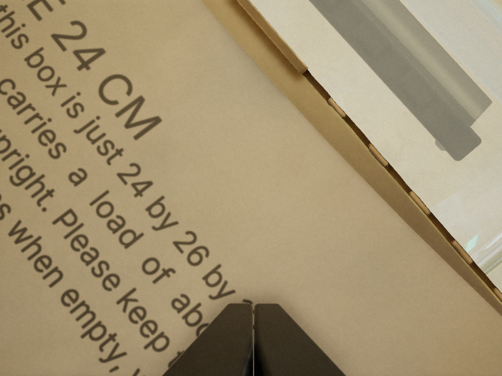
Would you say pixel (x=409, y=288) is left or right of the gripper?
Looks like right.
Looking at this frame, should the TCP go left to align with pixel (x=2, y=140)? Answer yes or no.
Yes
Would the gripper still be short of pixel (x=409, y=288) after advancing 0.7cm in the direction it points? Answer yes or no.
Yes
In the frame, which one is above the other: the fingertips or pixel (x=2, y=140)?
Pixel (x=2, y=140) appears above the fingertips in the frame.
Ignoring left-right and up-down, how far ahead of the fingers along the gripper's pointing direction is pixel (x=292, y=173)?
Still 0.027m.
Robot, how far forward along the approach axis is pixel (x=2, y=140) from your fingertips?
Around 0.025m forward.
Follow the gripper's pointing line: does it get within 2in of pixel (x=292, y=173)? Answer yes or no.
Yes
